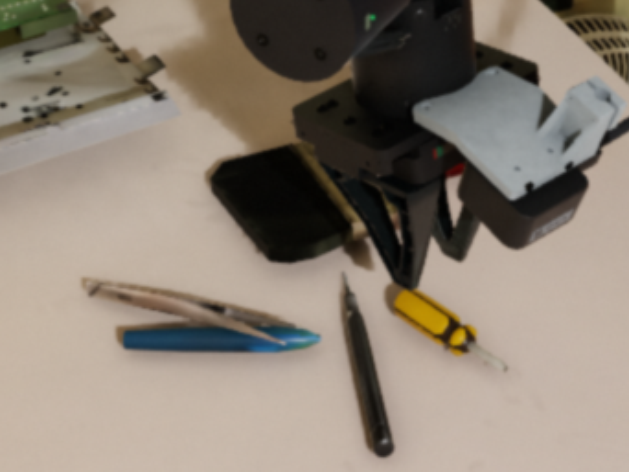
From the camera's viewpoint, is the yellow screwdriver @ (434, 329) closer in than the metal chassis @ (13, 89)?
Yes
I'm wondering how far the metal chassis @ (13, 89) is from the point at (315, 33). Reply in plain English.
approx 38.2 centimeters
What distance is the point at (357, 33) from the camera at? Reply in plain English.
About 65.1 centimeters from the camera.
